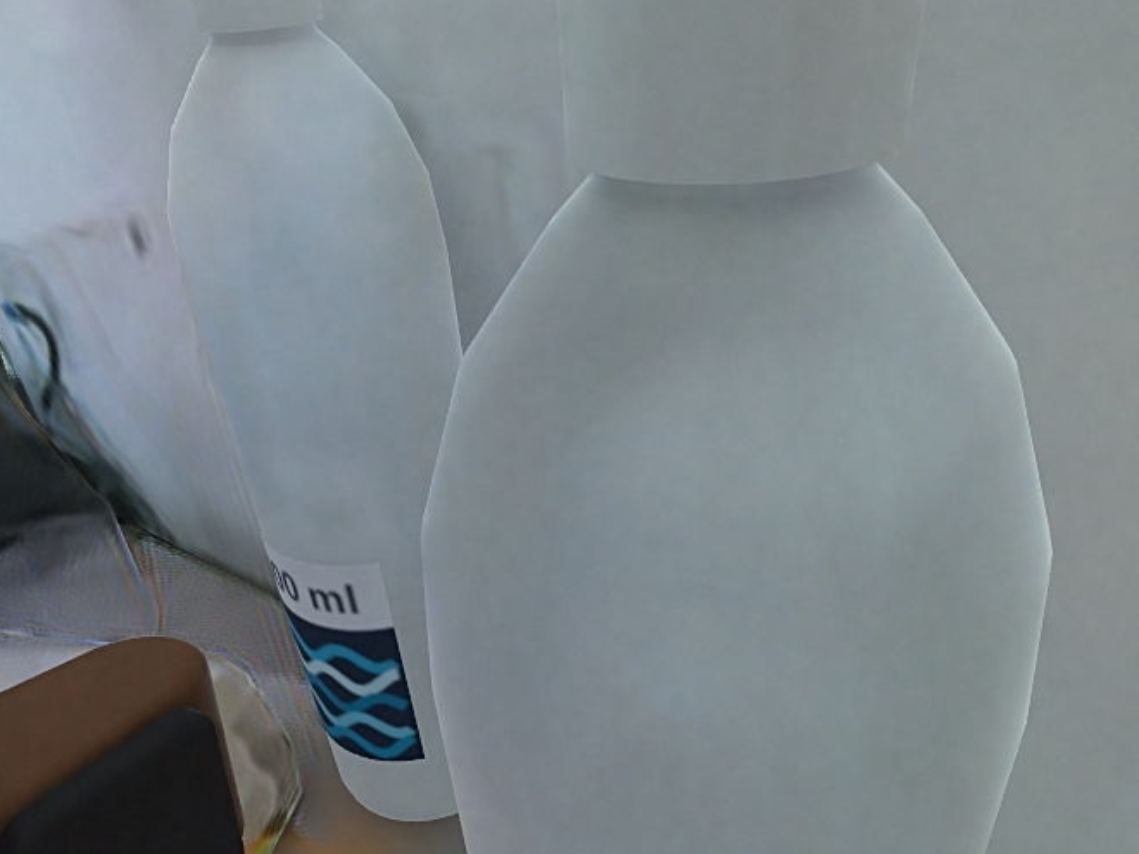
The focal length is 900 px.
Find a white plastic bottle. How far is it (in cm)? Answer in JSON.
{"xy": [685, 478], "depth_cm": 7.5}
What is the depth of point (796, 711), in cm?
7.9
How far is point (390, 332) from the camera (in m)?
0.244
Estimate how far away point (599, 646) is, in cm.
8.1
